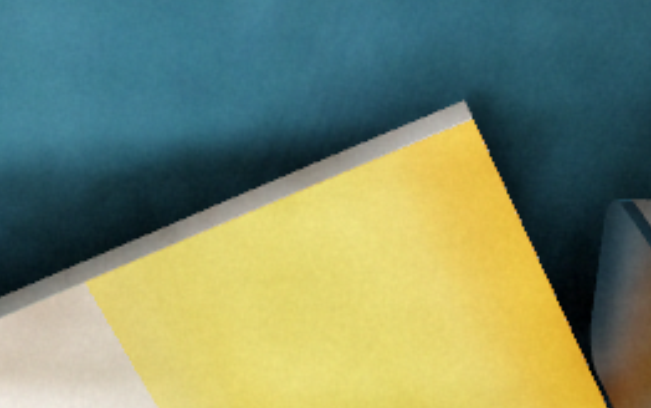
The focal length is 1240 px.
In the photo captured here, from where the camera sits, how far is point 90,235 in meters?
0.15

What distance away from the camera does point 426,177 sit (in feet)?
0.45

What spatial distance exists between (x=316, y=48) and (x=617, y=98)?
0.113 ft

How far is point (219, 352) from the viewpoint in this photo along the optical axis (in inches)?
5.71

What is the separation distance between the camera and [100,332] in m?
0.14

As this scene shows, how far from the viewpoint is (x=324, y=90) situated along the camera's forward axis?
5.56 inches

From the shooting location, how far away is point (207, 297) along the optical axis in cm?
14.2

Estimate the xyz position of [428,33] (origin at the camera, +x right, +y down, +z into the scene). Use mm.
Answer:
(11, -19, 139)

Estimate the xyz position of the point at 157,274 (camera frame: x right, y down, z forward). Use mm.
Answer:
(-19, 8, 141)

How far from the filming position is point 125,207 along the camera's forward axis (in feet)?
0.48

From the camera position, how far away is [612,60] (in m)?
0.14

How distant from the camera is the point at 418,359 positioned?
0.480 feet

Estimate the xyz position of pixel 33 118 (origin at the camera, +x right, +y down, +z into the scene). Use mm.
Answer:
(-34, -10, 141)
